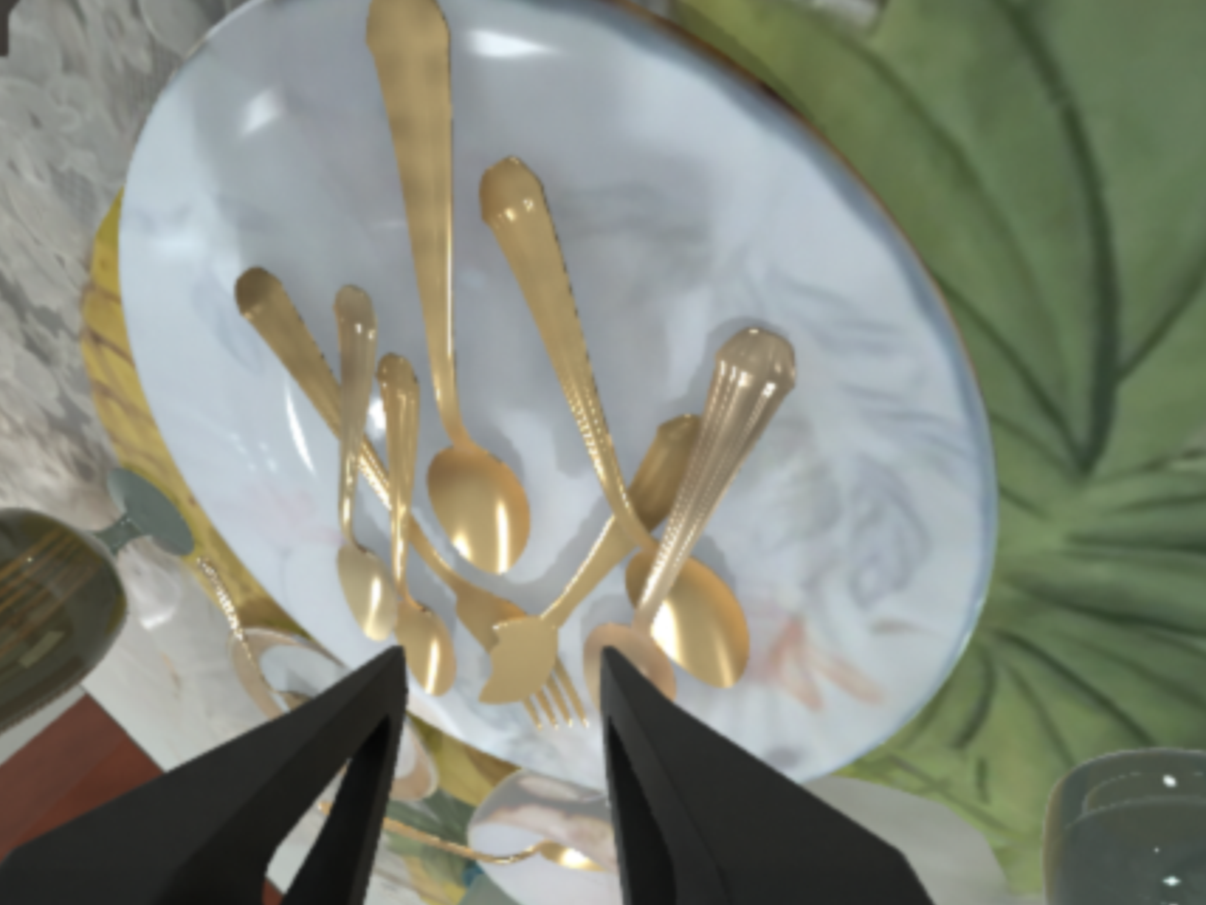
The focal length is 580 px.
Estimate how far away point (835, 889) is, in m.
0.051
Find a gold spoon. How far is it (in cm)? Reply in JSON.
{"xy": [488, 508], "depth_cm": 19.0}
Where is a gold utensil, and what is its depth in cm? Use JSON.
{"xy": [269, 314], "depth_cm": 17.3}
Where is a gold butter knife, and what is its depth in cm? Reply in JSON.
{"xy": [536, 644], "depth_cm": 20.2}
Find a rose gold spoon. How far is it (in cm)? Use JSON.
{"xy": [739, 373], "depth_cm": 11.9}
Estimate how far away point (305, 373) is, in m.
0.179
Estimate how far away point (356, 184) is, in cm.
14.2
